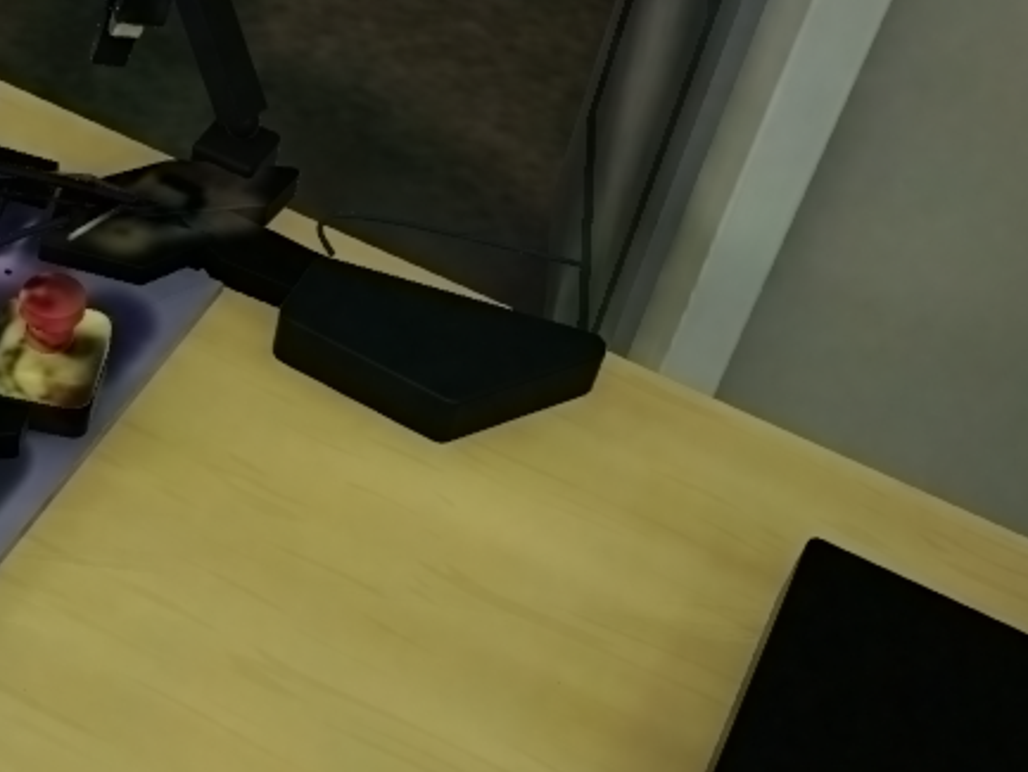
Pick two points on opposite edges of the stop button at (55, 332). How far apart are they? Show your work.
Physical span ≈ 9.2 cm
Opposite edges: (28, 415), (74, 278)
Apparent span = √((74 - 28)² + (415 - 278)²) = 145 px
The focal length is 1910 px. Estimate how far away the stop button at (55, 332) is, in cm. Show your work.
Distance from the camera = focal length × physical span / apparent span = 1910 × 9.2 / 145 = 121.2 cm
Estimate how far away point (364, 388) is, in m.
1.252
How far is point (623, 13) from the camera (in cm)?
253.6
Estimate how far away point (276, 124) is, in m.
2.923
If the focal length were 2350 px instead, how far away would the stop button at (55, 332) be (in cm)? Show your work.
Distance from the camera = focal length × physical span / apparent span = 2350 × 9.2 / 145 = 149.1 cm
